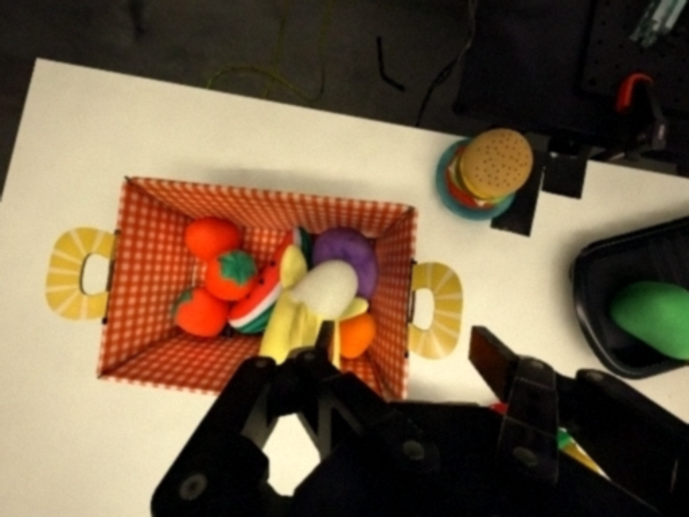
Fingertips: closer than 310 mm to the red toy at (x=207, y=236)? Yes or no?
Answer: yes
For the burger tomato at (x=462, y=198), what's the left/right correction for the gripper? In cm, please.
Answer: 9.8 cm to the right
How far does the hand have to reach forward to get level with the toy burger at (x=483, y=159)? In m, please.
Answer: 0.132 m
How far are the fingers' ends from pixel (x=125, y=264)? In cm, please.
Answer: 24.7 cm
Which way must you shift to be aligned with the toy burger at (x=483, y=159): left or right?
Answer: right
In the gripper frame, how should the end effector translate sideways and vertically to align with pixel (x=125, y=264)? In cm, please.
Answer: 23.3 cm to the left, then 2.3 cm up
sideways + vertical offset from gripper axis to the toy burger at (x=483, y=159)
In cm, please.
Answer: 10.1 cm to the right, then 12.1 cm up
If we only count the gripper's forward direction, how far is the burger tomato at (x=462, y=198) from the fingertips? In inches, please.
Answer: 6.7 in
